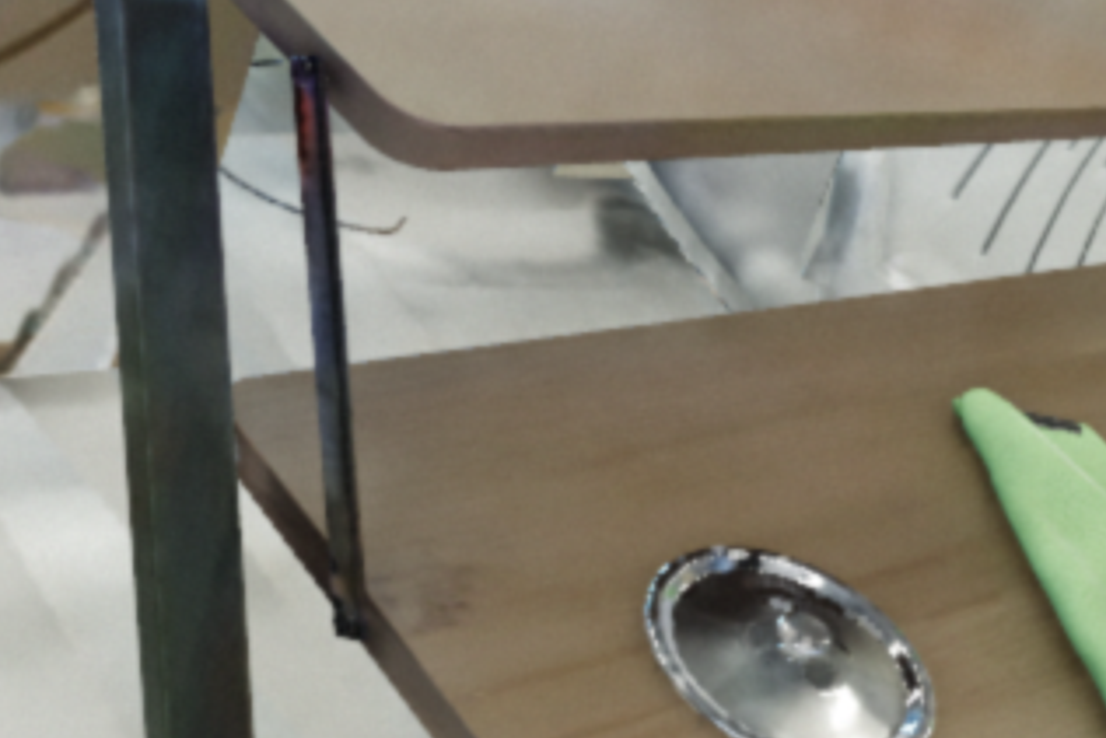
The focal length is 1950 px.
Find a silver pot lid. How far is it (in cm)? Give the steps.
Location: (750, 634)
Opposite edges: (649, 591), (930, 731)
Span in the image = √((930 − 649)² + (731 − 591)²) = 314 px
Real span ≈ 9.7 cm
Depth = focal length × real span ÷ span in the image = 1950 × 9.7 ÷ 314 = 60.2 cm
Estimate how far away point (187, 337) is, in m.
0.582
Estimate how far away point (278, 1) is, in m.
0.561
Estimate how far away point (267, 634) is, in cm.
153.8
